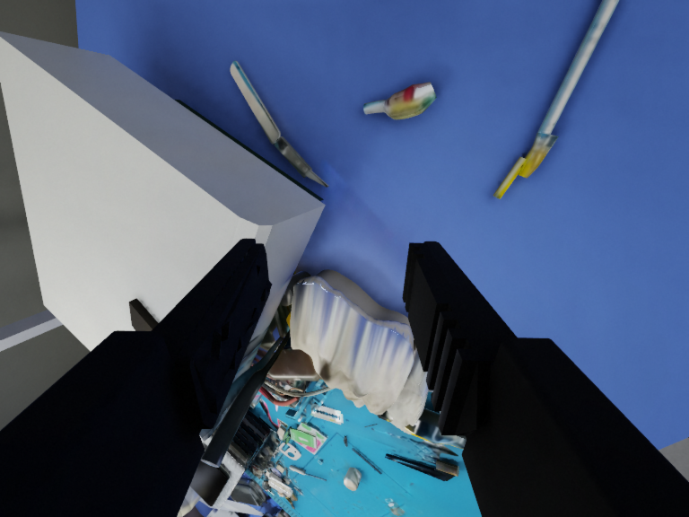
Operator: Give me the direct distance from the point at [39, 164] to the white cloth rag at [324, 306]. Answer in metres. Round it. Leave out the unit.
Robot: 0.23
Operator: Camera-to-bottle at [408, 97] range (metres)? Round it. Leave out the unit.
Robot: 0.18
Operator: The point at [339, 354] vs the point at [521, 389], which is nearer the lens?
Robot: point at [521, 389]
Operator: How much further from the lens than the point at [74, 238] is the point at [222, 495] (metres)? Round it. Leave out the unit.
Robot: 0.19
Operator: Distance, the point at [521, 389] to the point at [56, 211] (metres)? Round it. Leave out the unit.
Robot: 0.31
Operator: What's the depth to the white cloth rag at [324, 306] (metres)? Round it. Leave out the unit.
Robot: 0.24
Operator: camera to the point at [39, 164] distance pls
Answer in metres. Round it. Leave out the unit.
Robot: 0.21
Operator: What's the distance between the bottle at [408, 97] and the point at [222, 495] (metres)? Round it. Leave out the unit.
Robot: 0.54
